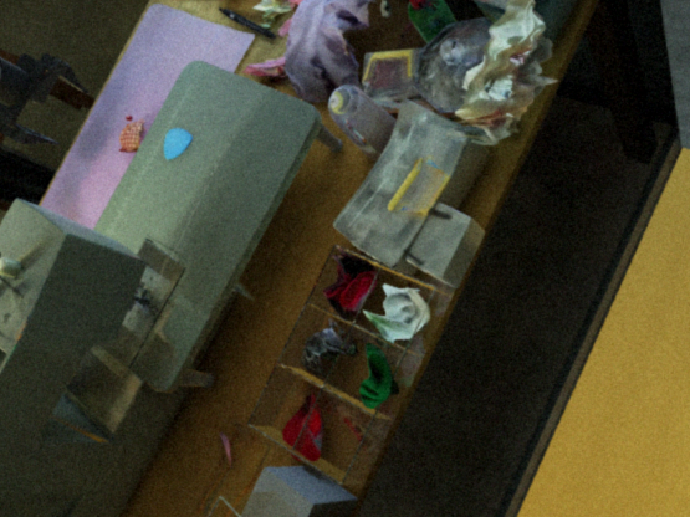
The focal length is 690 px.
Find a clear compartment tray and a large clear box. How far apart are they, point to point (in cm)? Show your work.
Clear compartment tray: pixel (300, 333), depth: about 81.2 cm
Large clear box: pixel (394, 180), depth: about 80.1 cm
Offset in the image plane: about 21.2 cm
Depth offset = 81.2 - 80.1 = 1.1 cm
Distance = sqrt(offset in the image plane^2 + depth offset^2) = sqrt(21.2^2 + 1.1^2) = 21.2 cm
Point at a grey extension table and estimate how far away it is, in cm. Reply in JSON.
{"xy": [282, 126], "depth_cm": 85.1}
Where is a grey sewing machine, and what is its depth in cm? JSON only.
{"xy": [44, 429], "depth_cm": 76.4}
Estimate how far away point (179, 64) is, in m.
1.105
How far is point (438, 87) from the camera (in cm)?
80.4
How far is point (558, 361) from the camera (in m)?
1.431
